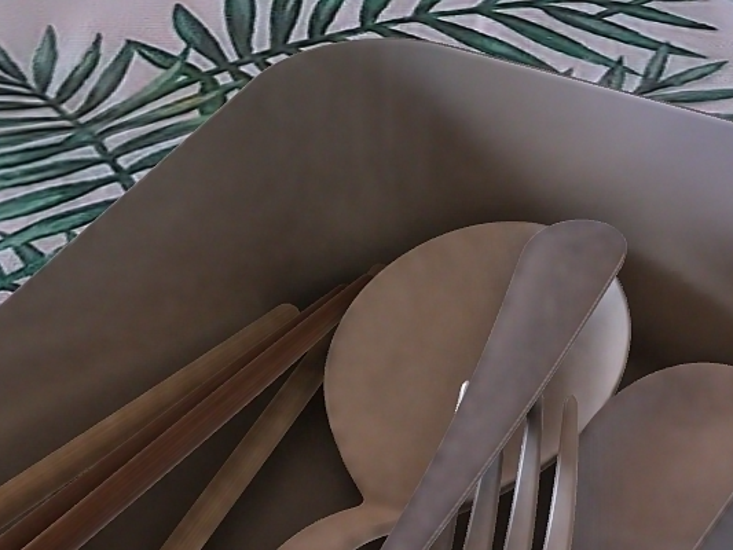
Please tell me the depth of the brown wooden chopstick near (x=183, y=431) as seen from the camera. In millimeters, please. Answer: approximately 452mm
Please tell me the depth of the steel fork near (x=553, y=279) as seen from the camera. In millimeters, please. Answer: approximately 475mm
Please tell me the depth of point (x=175, y=118) as seen from the camera. In millimeters, please. Answer: approximately 595mm
Please tell me the depth of point (x=310, y=278) as seen from the camera. In millimeters, please. Answer: approximately 534mm
Please tell me the depth of point (x=124, y=143) as seen from the camera. In millimeters, please. Answer: approximately 587mm
